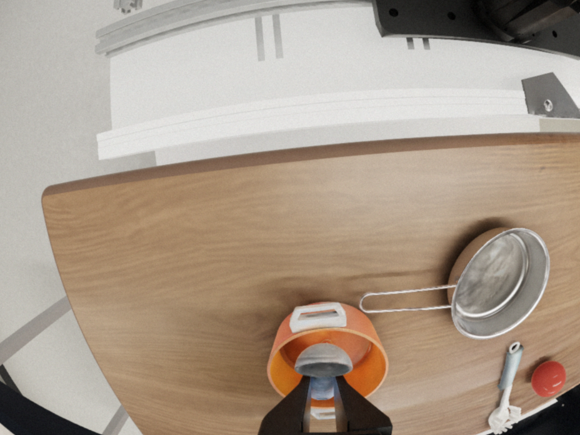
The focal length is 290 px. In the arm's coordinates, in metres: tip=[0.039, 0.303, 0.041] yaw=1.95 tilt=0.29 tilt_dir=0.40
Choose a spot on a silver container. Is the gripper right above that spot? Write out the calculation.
Silver container: at (512, 285)
Where the gripper would land: (322, 350)
Error right in the picture: about 0.170 m
Error up in the picture: about 0.043 m
Picture right, in the arm's axes = (cos(yaw), sin(yaw)) = (cos(1.95), sin(1.95)) = (-0.370, 0.929)
Picture up, in the arm's axes = (-sin(yaw), cos(yaw)) = (-0.929, -0.370)
Move = error right * picture right + error up * picture up = 0.170 * (-0.370, 0.929) + 0.043 * (-0.929, -0.370) = (-0.103, 0.142) m
Goal = tip + move = (0.039, 0.303) + (-0.103, 0.142) = (-0.064, 0.445) m
Length of the move = sqrt((-0.103)^2 + 0.142^2) = 0.175 m
Lined up (within 0.02 m)? 0.175 >= 0.02, so no
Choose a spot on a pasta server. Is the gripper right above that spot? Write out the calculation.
Pasta server: at (495, 422)
Where the gripper would land: (322, 350)
Error right in the picture: about 0.217 m
Error up in the picture: about -0.163 m
Picture right, in the arm's axes = (cos(yaw), sin(yaw)) = (cos(1.95), sin(1.95)) = (-0.370, 0.929)
Picture up, in the arm's axes = (-sin(yaw), cos(yaw)) = (-0.929, -0.370)
Move = error right * picture right + error up * picture up = 0.217 * (-0.370, 0.929) + (-0.163) * (-0.929, -0.370) = (0.071, 0.262) m
Goal = tip + move = (0.039, 0.303) + (0.071, 0.262) = (0.110, 0.565) m
Length of the move = sqrt(0.071^2 + 0.262^2) = 0.271 m
Lined up (within 0.02 m)? 0.271 >= 0.02, so no
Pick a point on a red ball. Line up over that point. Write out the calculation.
Red ball: at (550, 376)
Where the gripper would land: (322, 350)
Error right in the picture: about 0.255 m
Error up in the picture: about -0.077 m
Picture right, in the arm's axes = (cos(yaw), sin(yaw)) = (cos(1.95), sin(1.95)) = (-0.370, 0.929)
Picture up, in the arm's axes = (-sin(yaw), cos(yaw)) = (-0.929, -0.370)
Move = error right * picture right + error up * picture up = 0.255 * (-0.370, 0.929) + (-0.077) * (-0.929, -0.370) = (-0.023, 0.265) m
Goal = tip + move = (0.039, 0.303) + (-0.023, 0.265) = (0.016, 0.568) m
Length of the move = sqrt((-0.023)^2 + 0.265^2) = 0.266 m
Lined up before the move (within 0.02 m)? 0.266 >= 0.02, so no
